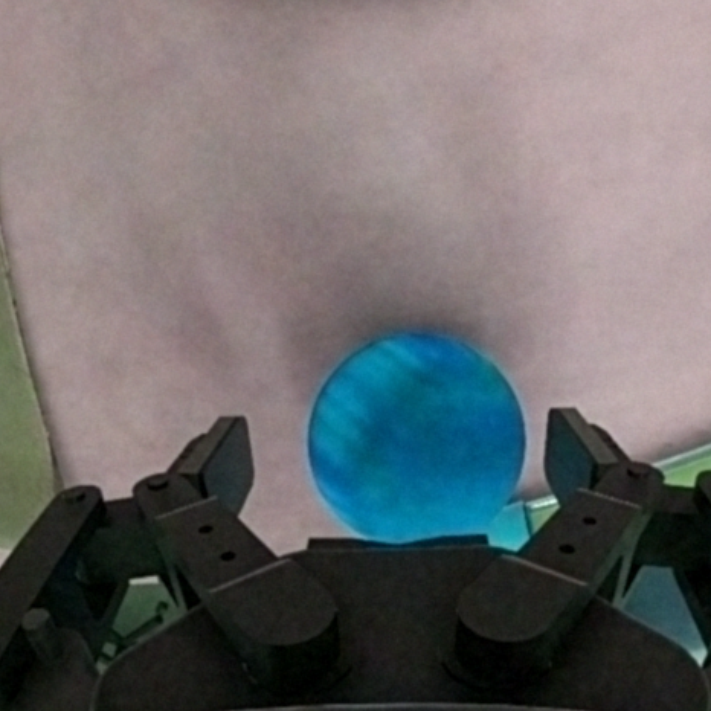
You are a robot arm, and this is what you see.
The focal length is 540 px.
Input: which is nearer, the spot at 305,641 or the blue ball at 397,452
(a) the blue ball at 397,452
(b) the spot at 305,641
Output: b
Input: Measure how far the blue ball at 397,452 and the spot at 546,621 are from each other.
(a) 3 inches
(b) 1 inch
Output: a
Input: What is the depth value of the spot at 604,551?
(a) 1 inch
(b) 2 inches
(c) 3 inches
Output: c
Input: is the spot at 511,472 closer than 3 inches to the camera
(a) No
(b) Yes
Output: a
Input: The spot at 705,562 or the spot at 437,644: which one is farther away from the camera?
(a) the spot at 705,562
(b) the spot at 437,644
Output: a
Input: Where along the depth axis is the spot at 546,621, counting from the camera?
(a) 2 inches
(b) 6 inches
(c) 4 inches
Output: a
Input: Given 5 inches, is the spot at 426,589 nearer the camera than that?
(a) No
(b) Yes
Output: b
